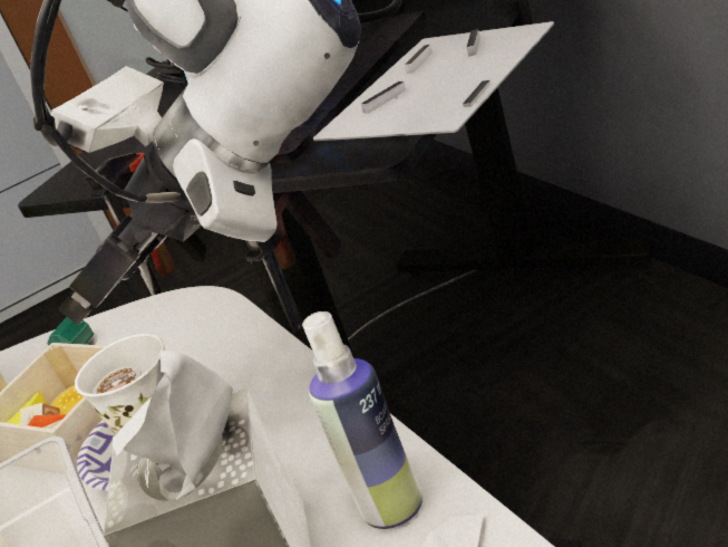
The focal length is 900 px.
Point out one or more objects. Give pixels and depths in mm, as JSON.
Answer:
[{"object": "spray bottle", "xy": [377, 496], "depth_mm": 697}, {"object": "white board", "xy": [498, 48], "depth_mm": 1143}, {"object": "tissue", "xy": [171, 426], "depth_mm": 610}, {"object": "metal bar", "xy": [399, 86], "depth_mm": 1110}]

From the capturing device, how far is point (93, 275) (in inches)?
27.87

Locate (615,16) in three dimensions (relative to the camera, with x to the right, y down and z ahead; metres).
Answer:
(0.511, -0.522, 1.844)

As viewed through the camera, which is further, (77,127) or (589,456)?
(589,456)

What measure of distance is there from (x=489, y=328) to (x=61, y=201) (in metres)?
1.167

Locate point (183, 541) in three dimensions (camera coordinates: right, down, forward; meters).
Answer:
(-0.126, 0.187, 0.630)

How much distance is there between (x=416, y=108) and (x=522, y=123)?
1365 mm

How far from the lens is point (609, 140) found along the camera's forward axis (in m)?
2.071

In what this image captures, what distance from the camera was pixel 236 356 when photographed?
3.298 feet

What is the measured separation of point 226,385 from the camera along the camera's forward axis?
65.6cm

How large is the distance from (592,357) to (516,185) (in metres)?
0.460

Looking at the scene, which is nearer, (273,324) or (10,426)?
(10,426)

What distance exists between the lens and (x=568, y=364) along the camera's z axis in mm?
1912

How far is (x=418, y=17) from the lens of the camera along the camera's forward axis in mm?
1353

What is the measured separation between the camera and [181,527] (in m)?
0.623

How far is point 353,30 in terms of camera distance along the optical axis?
25.74 inches

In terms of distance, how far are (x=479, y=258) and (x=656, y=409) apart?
671 millimetres

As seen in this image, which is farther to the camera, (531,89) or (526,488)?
(531,89)
